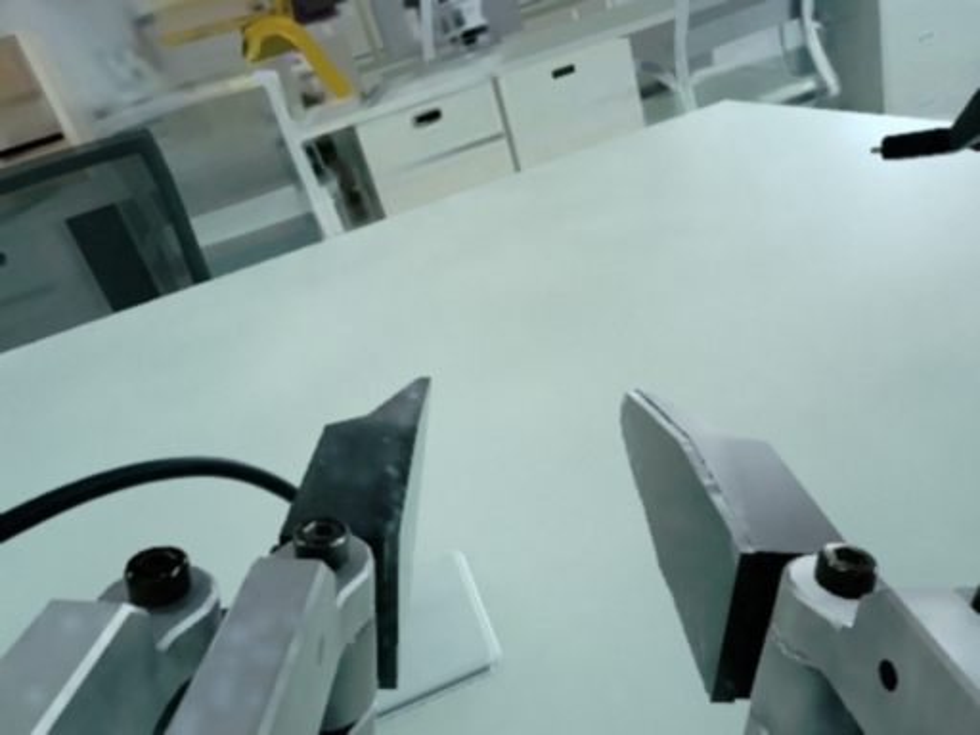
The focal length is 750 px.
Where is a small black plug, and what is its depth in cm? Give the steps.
Location: (902, 142)
Edge pixels: (871, 149), (949, 140)
Span in pixels = √((949 - 871)² + (149 - 140)²) = 79 px
Physical span ≈ 3.0 cm
Depth = focal length · physical span / span in pixels = 750 · 3.0 / 79 = 28.5 cm
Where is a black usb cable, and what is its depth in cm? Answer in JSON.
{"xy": [39, 513], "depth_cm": 15.5}
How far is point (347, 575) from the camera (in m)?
0.068
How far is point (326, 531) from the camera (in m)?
0.070
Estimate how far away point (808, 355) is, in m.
0.332
